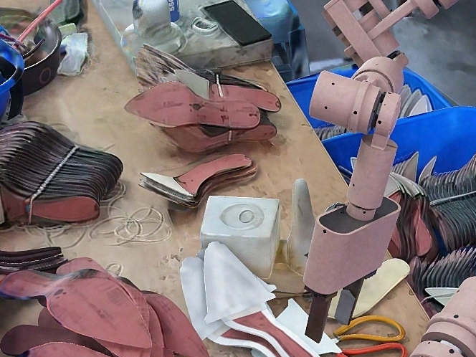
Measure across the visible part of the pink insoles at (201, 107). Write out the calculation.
Physical span ≈ 26.8 cm
Opposite edges: (141, 88), (277, 131)
Span in pixels = sqrt((277 - 141)^2 + (131 - 88)^2) = 143 px
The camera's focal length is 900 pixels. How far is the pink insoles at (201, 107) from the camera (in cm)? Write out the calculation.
Distance from the camera = focal length * physical span / span in pixels = 900 * 26.8 / 143 = 168.7 cm
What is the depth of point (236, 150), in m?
1.708
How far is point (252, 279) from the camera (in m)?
1.393
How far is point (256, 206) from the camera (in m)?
1.414
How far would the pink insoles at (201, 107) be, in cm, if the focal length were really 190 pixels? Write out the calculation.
Distance from the camera = focal length * physical span / span in pixels = 190 * 26.8 / 143 = 35.6 cm
